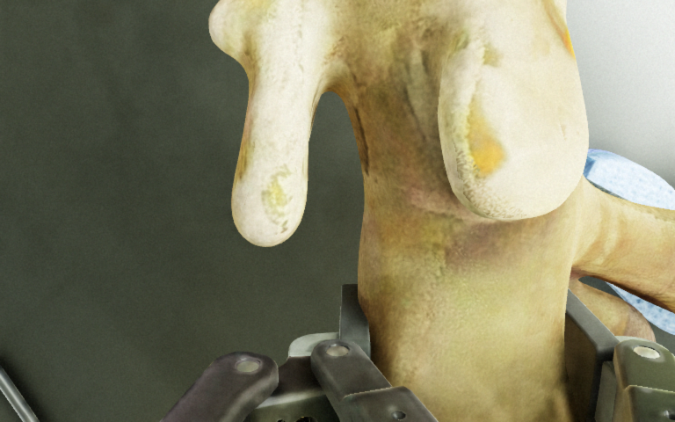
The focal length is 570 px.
1. Find the real distance, not the image one, between the point at (277, 328) and the point at (380, 341).
a. 397 millimeters
b. 220 millimeters
c. 122 millimeters
d. 715 millimeters
b
2. Next, the distance between the point at (378, 100) and the point at (79, 324).
a. 288 millimeters
b. 507 millimeters
a
3. Ranking the point at (68, 34) and the point at (378, 100) by distance from the camera, which comes out farther?
a. the point at (68, 34)
b. the point at (378, 100)
a
4. Range to the point at (79, 324)?
a. 342 millimeters
b. 242 millimeters
a
5. Give me the range from the camera to the point at (277, 328).
a. 54 millimeters
b. 100 millimeters
c. 185 millimeters
d. 344 millimeters
d
